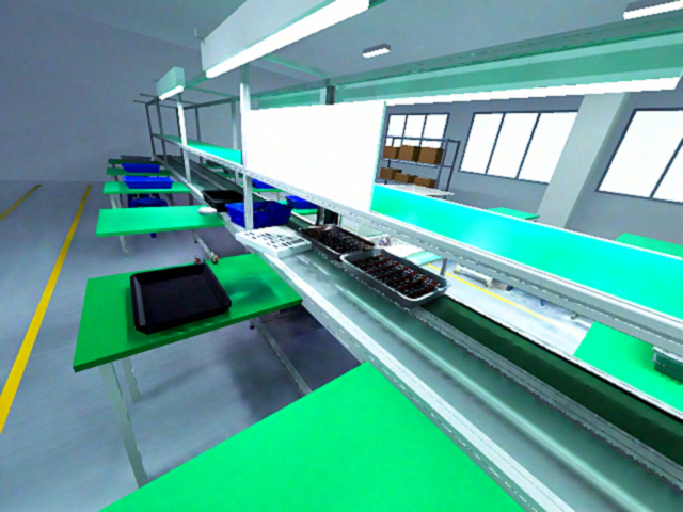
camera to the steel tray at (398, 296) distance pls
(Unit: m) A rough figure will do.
1.11 meters.
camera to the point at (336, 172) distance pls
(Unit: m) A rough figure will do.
0.89 meters.
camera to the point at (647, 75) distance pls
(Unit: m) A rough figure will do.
0.76 meters.
